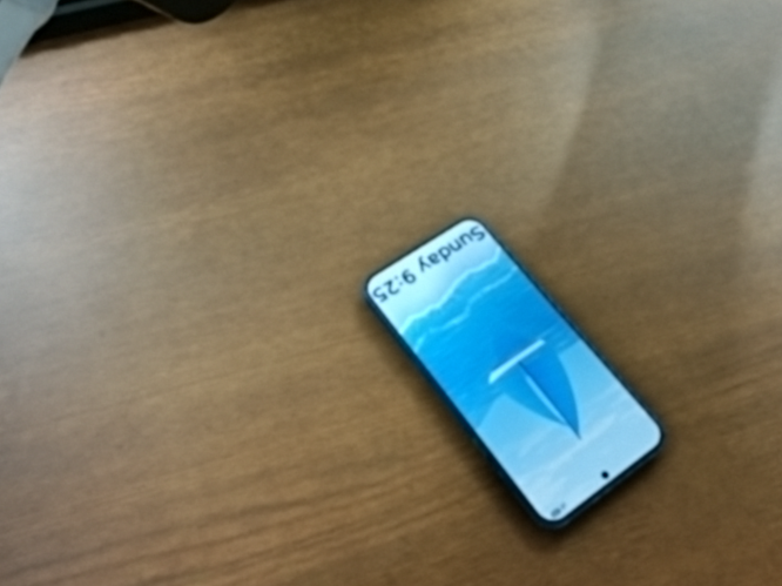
how far away is the blue screen phone at (452,314) from the camera in this shot
[a] 95 cm [b] 48 cm
b
With the gripper opened to 10 cm, will the blue screen phone at (452,314) fit between the fingers?
[a] No [b] Yes
b
How long is the blue screen phone at (452,314) at its longest point?
[a] 16 cm [b] 27 cm [c] 9 cm [d] 6 cm
a
